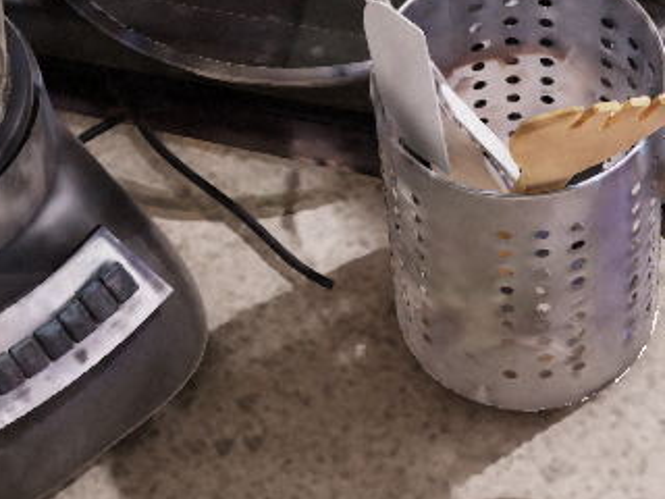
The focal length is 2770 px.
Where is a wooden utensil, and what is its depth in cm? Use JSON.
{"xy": [566, 138], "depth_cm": 102.4}
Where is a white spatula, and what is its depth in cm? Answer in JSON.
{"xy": [391, 71], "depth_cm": 111.2}
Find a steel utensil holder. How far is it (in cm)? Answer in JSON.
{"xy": [470, 296], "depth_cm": 116.8}
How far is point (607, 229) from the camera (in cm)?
112.8
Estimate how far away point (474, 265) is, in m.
1.145
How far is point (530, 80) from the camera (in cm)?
122.6
